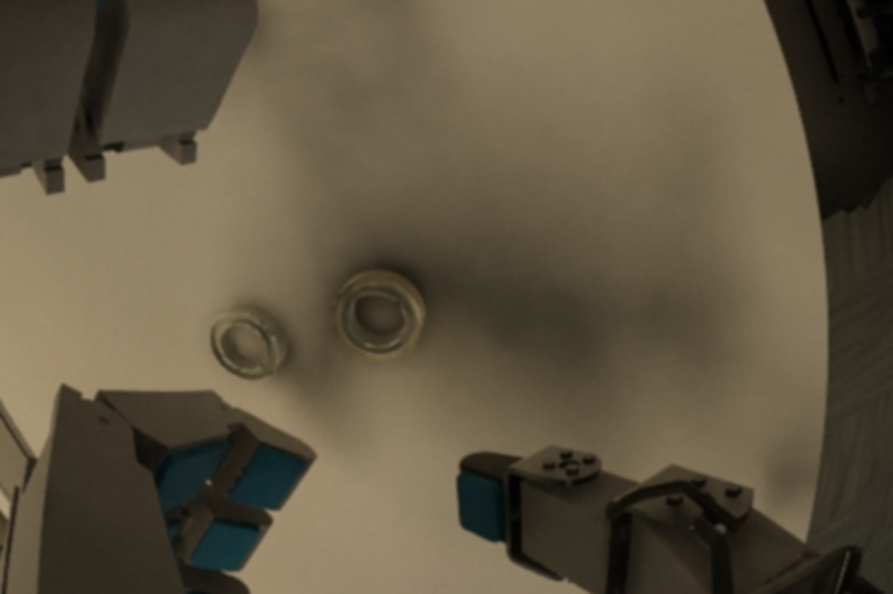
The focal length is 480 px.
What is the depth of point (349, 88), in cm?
19.9
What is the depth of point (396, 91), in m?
0.196
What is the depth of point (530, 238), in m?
0.203
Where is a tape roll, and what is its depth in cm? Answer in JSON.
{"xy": [388, 279], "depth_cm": 20.8}
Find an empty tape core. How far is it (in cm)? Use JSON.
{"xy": [271, 327], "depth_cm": 22.6}
